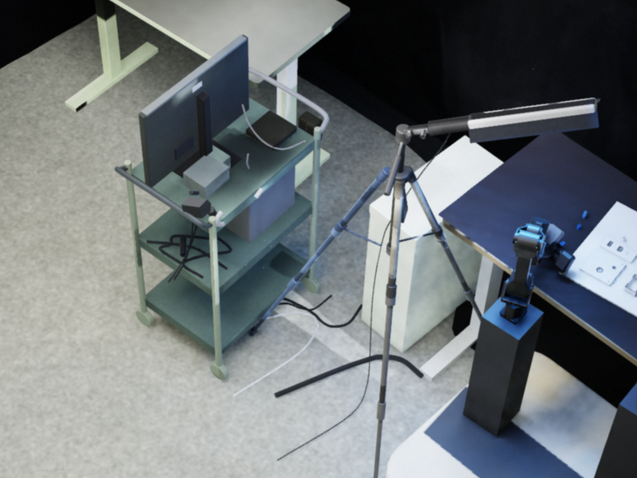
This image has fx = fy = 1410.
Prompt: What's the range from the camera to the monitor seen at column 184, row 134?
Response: approximately 4.61 m

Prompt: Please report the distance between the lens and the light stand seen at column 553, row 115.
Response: approximately 4.00 m

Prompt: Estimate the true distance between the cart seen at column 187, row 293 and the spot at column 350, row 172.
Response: approximately 1.02 m

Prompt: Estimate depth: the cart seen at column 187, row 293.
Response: approximately 5.28 m

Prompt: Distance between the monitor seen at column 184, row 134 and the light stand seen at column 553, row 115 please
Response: approximately 1.26 m

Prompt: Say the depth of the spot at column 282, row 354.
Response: approximately 5.31 m

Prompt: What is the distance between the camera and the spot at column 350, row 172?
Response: approximately 5.92 m

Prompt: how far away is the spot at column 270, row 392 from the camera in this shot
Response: approximately 5.20 m

